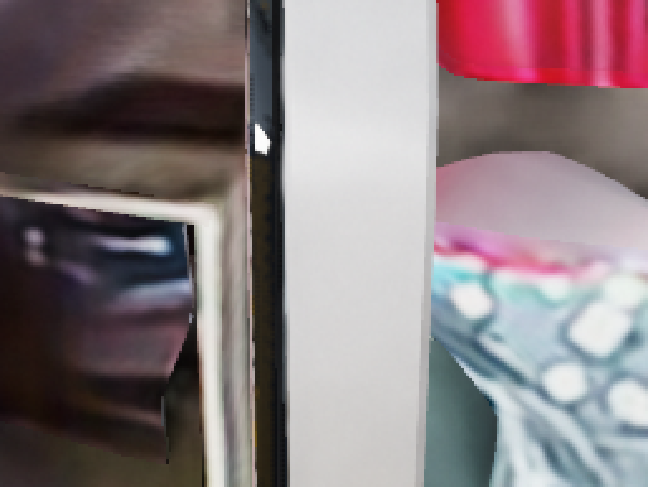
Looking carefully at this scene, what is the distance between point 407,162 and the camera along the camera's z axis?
64mm

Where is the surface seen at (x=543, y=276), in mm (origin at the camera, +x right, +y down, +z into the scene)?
(39, 6, 300)

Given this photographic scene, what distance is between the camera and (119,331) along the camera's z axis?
0.962ft

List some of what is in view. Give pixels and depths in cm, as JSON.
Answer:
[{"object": "smartphone", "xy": [371, 140], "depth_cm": 6.3}]

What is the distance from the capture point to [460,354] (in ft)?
1.080

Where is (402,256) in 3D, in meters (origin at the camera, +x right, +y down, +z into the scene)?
(0.003, 0.000, 0.065)

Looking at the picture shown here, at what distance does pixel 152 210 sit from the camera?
0.799ft

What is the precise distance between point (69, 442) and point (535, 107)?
4.24 inches

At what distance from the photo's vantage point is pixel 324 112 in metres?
0.063

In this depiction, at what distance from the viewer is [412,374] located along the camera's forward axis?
0.069m

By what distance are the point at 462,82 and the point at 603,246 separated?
45 mm

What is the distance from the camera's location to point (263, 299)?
2.69 inches

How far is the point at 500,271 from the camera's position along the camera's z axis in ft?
0.978
